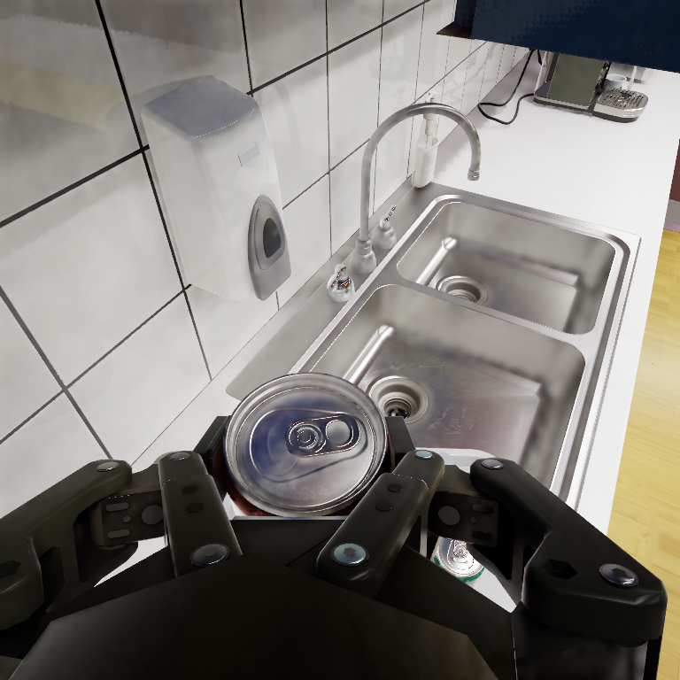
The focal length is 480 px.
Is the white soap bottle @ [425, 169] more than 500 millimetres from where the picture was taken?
yep
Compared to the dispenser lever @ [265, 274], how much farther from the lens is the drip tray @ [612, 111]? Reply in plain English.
Around 910 millimetres deeper.
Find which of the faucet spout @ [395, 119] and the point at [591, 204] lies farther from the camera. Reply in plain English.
Farther: the point at [591, 204]
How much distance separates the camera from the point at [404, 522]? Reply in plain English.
Close to 101 millimetres.
